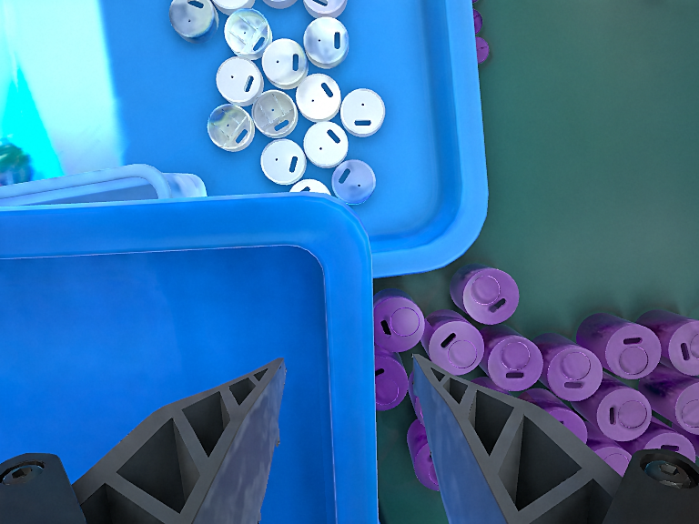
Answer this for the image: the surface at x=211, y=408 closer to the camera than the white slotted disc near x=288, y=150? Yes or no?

Yes.

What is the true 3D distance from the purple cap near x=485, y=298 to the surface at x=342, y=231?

A straight line from the purple cap near x=485, y=298 to the surface at x=342, y=231 would be 14.0 cm long.

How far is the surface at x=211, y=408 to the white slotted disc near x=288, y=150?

Measured in 3D, the distance from the surface at x=211, y=408 to the white slotted disc near x=288, y=150 is 17.1 cm.

